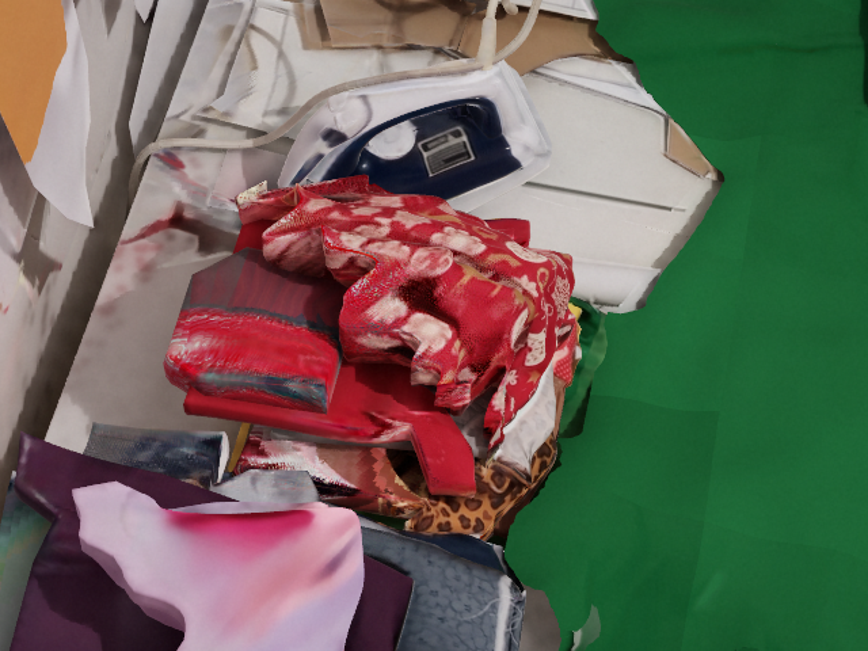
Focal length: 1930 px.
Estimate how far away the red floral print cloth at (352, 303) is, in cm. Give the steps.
Physical size ≈ 26.1 cm
Endpoints: (208, 267), (553, 353)
Size in the image = sqrt((553 - 208)^2 + (353 - 267)^2) = 356 px
Distance = focal length * physical size / size in the image = 1930 * 26.1 / 356 = 141.5 cm
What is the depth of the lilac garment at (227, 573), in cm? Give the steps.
Physical size ≈ 16.2 cm
Endpoints: (96, 561), (362, 587)
Size in the image = sqrt((362 - 96)^2 + (587 - 561)^2) = 267 px
Distance = focal length * physical size / size in the image = 1930 * 16.2 / 267 = 117.1 cm
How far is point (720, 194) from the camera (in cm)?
160.3
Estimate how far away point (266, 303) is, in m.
1.381
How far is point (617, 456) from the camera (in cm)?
144.5
